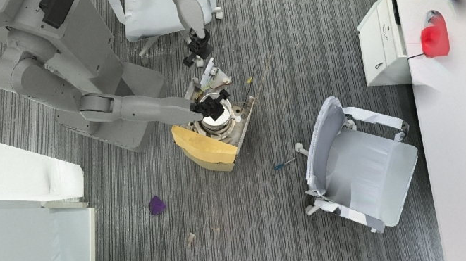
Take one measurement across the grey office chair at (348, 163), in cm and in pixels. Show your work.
Real size ≈ 71.2 cm
Endpoints: (295, 148), (410, 181)
Size in the image = √((410 − 295)² + (181 − 148)²) = 120 px
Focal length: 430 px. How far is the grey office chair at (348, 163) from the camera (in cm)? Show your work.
Distance = focal length × real size / size in the image = 430 × 71.2 / 120 = 255.1 cm
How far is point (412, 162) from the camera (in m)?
2.39
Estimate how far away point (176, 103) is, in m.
1.77
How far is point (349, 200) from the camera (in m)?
2.33
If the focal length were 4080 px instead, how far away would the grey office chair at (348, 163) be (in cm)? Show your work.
Distance = focal length × real size / size in the image = 4080 × 71.2 / 120 = 2420.8 cm
